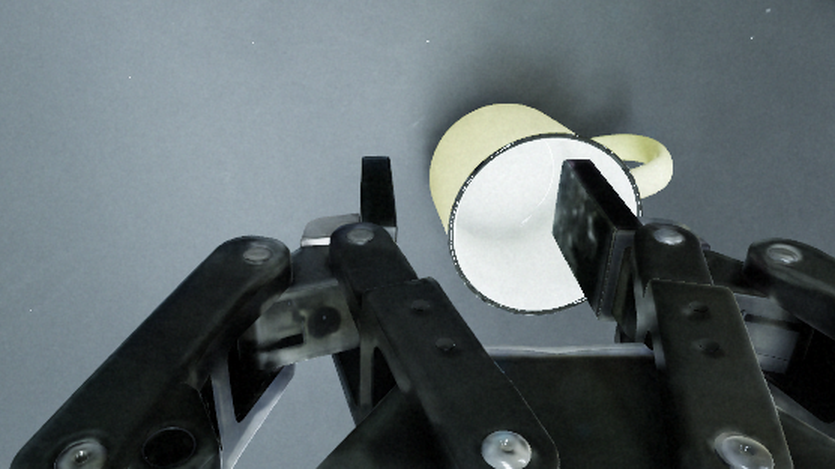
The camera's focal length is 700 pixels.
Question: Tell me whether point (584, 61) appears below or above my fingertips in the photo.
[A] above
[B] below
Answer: A

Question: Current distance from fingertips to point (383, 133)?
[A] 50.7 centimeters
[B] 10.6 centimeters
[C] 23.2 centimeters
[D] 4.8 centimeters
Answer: C

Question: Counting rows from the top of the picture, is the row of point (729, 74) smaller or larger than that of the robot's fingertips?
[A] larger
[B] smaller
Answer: B

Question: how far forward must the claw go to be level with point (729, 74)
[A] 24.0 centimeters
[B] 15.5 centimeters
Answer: A

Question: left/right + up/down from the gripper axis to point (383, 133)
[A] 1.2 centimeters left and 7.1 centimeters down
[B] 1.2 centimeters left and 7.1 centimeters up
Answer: A

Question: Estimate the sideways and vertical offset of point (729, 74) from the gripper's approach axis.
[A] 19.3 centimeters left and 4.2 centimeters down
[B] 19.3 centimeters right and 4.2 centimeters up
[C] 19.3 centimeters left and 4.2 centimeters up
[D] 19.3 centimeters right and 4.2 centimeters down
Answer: D

